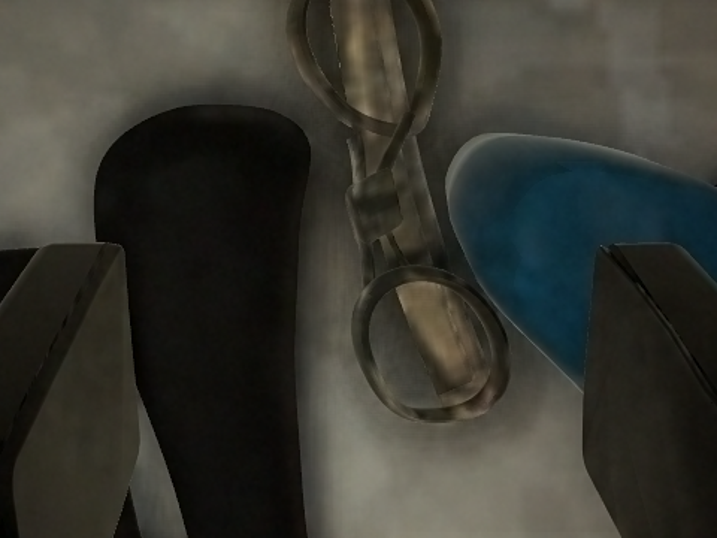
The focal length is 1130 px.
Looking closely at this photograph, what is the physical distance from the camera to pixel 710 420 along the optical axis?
2.86 inches

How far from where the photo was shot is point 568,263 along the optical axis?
14.4 cm

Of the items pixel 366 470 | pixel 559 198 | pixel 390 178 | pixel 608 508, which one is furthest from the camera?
pixel 366 470

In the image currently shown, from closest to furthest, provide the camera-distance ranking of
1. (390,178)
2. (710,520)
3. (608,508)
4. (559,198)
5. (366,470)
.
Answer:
(710,520) < (608,508) < (559,198) < (390,178) < (366,470)

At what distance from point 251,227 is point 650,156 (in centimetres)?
6.6

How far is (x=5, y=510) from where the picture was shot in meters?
0.065

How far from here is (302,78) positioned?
0.603ft

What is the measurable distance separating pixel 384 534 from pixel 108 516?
11.7cm

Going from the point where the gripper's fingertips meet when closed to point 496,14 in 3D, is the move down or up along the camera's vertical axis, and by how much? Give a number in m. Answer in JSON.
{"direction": "up", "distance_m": 0.047}

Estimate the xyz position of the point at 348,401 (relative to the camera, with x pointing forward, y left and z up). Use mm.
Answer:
(196, 2, -23)

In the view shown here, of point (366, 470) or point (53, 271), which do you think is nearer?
point (53, 271)

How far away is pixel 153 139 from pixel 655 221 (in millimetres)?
80

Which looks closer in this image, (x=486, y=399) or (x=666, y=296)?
(x=666, y=296)

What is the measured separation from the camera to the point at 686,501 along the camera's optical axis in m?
0.077

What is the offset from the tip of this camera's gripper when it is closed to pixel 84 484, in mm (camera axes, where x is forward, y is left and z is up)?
(-21, 20, -10)

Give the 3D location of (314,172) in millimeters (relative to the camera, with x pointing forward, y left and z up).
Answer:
(187, 7, 16)

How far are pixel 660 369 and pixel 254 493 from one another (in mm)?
124

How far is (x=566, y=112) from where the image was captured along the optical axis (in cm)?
18.5

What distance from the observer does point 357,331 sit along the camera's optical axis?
0.182 metres

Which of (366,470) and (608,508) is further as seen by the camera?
(366,470)

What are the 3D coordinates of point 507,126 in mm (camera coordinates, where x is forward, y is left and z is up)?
(186, -24, 23)

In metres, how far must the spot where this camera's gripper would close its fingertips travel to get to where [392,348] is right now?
0.091

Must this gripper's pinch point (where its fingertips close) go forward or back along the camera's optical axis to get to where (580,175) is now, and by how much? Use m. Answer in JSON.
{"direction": "forward", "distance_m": 0.044}

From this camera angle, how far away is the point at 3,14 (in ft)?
0.595

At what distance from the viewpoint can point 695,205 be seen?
0.481ft

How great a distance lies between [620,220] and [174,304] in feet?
0.256

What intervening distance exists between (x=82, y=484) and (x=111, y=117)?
113mm
